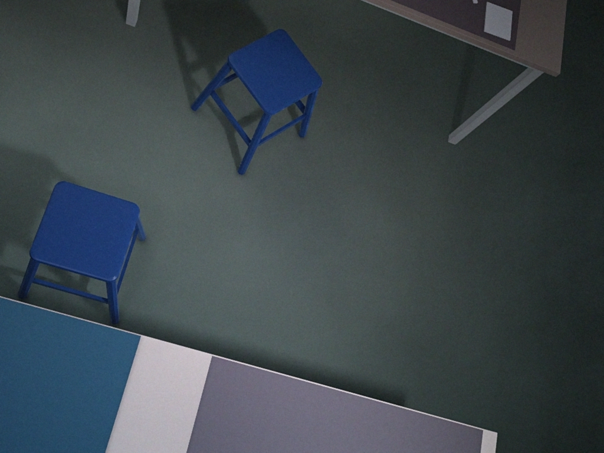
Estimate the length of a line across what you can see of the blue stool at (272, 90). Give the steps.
Actual size ≈ 39.5 cm
Endpoints: (230, 122), (310, 63)
Size in the image = √((310 − 230)² + (122 − 63)²) = 99 px
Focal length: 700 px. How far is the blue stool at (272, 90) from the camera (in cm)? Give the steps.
Distance = focal length × actual size ÷ size in the image = 700 × 39.5 ÷ 99 = 279.3 cm
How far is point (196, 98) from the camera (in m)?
2.896
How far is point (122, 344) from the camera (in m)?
1.860
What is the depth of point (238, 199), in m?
2.901
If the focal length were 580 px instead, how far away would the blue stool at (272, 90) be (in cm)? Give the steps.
Distance = focal length × actual size ÷ size in the image = 580 × 39.5 ÷ 99 = 231.4 cm
